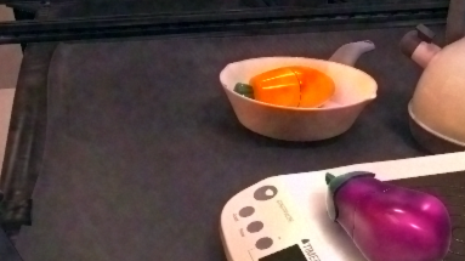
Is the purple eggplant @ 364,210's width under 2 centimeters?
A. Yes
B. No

B. No

